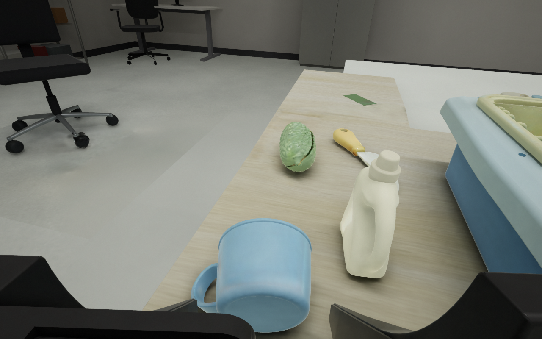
- Does the green toy vegetable have a width larger than 2 centimetres?
- yes
- Which object has the greater depth, the green toy vegetable or the blue cup at pixel (254, 280)?
- the green toy vegetable
